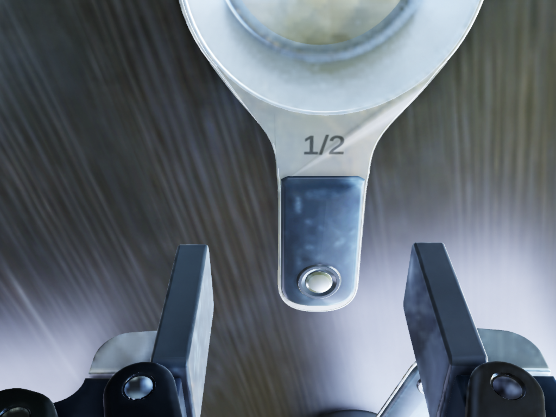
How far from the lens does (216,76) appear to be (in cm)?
17.7

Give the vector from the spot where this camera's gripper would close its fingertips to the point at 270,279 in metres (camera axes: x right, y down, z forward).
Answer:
(-0.011, 0.014, 0.085)

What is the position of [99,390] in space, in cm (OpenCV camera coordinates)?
(-3.2, 3.2, 9.8)

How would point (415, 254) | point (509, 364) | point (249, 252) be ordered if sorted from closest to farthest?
point (509, 364) → point (415, 254) → point (249, 252)

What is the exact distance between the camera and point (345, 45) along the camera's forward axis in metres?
0.170

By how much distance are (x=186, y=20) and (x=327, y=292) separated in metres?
0.092

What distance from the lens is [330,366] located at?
25.2cm

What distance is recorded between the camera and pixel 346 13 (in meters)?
0.165

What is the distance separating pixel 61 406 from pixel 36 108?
0.119m

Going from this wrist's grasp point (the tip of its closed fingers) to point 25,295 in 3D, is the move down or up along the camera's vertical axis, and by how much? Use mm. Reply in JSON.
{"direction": "down", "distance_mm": 21}

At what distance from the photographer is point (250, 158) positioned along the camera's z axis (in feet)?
0.635

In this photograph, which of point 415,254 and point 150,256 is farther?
point 150,256

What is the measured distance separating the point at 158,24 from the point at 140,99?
0.085ft

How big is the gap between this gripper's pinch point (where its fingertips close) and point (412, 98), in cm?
5.2

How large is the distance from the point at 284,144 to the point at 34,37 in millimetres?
87

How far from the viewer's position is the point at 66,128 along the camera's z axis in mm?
187

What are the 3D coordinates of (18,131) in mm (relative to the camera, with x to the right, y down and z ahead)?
(-88, -26, 188)

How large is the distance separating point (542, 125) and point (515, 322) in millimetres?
93

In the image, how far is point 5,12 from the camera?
16.6 cm

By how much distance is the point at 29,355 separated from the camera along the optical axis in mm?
249

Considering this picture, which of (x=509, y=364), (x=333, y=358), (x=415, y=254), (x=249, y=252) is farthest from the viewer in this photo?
(x=333, y=358)

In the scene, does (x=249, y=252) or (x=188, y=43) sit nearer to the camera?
(x=188, y=43)

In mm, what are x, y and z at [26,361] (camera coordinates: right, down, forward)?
(-114, 70, 251)

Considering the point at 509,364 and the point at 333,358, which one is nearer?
the point at 509,364

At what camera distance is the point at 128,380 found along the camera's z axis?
0.308 ft

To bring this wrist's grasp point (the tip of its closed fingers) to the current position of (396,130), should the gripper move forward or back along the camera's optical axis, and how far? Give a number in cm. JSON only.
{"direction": "forward", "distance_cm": 4.9}

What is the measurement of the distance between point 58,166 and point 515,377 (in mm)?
162
